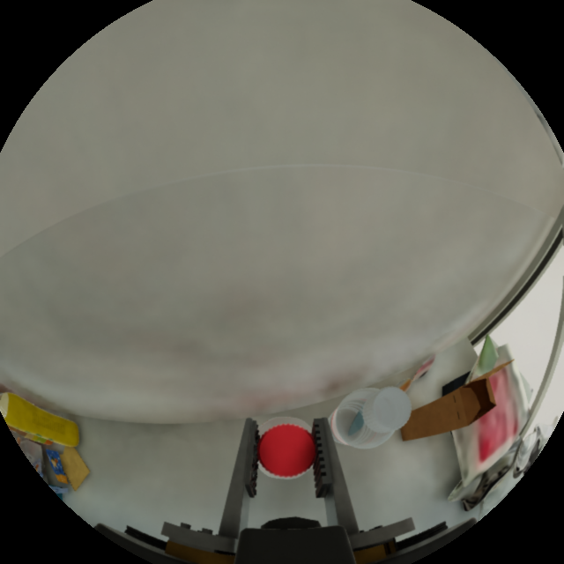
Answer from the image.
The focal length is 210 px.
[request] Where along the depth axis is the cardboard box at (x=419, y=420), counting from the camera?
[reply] approximately 21.4 cm
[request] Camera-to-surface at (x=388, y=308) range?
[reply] approximately 11.7 cm
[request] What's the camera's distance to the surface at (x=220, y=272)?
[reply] approximately 6.9 cm
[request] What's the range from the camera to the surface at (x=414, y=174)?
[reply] approximately 5.6 cm
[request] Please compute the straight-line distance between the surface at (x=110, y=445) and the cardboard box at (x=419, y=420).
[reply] approximately 51.1 cm
